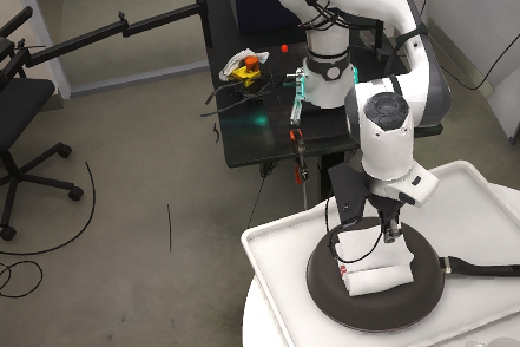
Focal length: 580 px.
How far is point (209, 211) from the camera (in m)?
2.552
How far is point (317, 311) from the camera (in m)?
1.295
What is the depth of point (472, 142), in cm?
267.8
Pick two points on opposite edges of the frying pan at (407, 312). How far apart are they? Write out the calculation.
Actual span: about 21.6 cm
Edge pixels: (410, 225), (424, 317)
Span in pixels = sqrt((424 - 410)^2 + (317 - 225)^2) = 93 px
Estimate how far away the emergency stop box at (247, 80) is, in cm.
172.1
